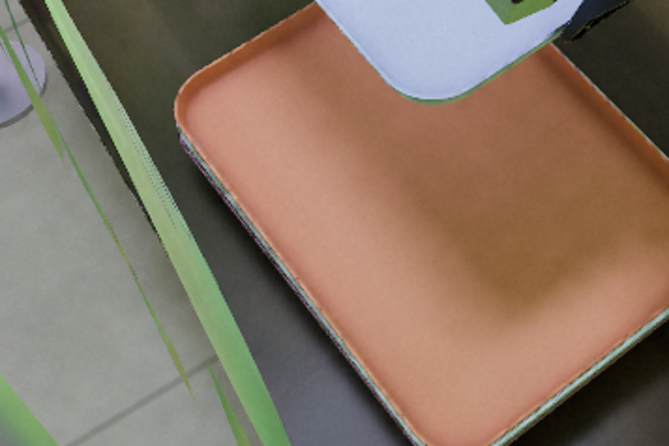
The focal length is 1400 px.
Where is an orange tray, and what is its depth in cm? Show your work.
Position in the image: (475, 212)
Opposite edges: (302, 290), (583, 75)
Apparent size = √((583 - 302)² + (290 - 75)²) = 354 px
Physical size ≈ 22.1 cm
Depth = focal length · physical size / apparent size = 1400 · 22.1 / 354 = 87.4 cm
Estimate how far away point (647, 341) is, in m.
0.821
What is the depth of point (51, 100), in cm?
184.6
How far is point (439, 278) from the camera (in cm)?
81.6
